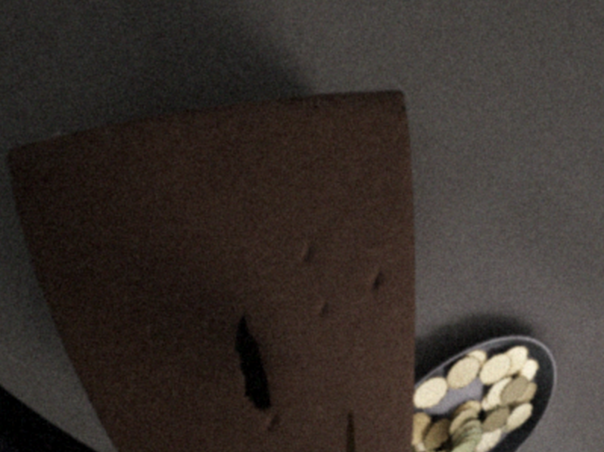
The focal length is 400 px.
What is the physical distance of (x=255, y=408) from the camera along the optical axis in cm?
14.5

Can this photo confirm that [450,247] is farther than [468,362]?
No

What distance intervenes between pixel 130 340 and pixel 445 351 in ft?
0.805

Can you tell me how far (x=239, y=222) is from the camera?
123 mm

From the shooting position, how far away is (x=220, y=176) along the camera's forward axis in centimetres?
11.8

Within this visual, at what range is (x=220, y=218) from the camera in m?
0.121

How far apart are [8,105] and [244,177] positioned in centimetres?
17.9

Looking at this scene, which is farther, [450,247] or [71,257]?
[450,247]

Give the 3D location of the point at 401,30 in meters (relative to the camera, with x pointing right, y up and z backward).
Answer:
(0.059, 0.119, -0.216)

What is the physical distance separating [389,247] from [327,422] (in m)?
0.081

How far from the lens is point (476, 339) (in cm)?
29.4

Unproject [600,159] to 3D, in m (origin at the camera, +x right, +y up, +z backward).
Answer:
(0.256, 0.058, -0.273)

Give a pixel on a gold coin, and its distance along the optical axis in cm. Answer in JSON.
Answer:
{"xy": [471, 363], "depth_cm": 29.3}

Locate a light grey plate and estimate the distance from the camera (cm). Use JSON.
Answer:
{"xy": [542, 377], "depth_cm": 32.0}

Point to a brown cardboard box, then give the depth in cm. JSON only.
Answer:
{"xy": [188, 357], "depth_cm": 13.3}

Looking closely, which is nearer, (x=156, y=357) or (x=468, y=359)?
(x=156, y=357)

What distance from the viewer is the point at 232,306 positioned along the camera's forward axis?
131 millimetres

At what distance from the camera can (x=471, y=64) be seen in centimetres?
23.0

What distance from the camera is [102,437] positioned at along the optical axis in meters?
0.255

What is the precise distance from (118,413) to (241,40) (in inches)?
7.58
